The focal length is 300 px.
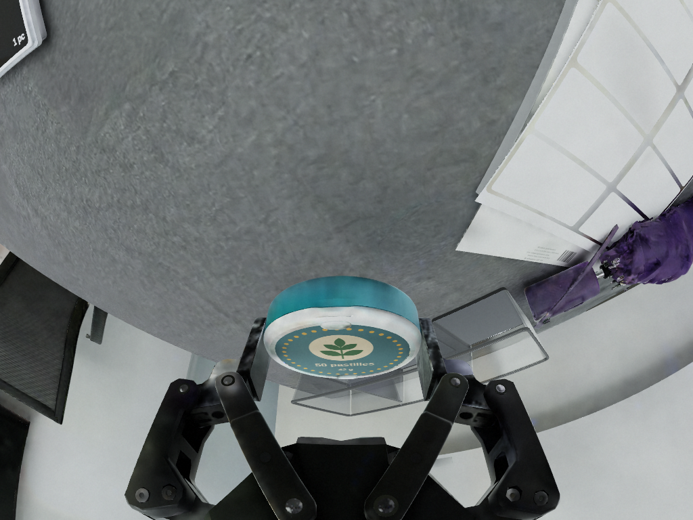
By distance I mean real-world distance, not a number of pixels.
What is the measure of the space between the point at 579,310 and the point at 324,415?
50.2cm

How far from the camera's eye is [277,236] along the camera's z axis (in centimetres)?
22.5

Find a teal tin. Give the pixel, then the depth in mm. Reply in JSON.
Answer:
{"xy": [328, 292], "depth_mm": 122}

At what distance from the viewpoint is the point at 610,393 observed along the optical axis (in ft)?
0.815

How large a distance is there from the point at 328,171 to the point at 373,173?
0.028m

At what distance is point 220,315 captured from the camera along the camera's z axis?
319 millimetres

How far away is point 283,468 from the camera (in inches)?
2.90

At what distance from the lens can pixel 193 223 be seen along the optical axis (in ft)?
0.697

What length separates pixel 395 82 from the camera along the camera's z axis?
0.137m

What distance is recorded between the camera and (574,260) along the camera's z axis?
23.9cm

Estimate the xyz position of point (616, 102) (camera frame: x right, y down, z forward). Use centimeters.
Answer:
(17.0, -9.9, 11.9)

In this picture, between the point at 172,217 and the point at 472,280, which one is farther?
the point at 472,280

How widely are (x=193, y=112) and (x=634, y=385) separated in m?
0.507

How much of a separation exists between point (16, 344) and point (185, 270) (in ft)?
3.152

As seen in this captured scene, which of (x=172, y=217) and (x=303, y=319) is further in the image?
(x=172, y=217)

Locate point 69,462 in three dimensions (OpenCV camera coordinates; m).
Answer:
(-1.219, 0.889, 0.714)

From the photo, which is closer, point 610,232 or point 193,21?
point 193,21

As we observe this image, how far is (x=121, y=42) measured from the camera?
0.105 metres

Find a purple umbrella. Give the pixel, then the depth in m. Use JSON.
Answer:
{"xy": [656, 247], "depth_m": 0.171}
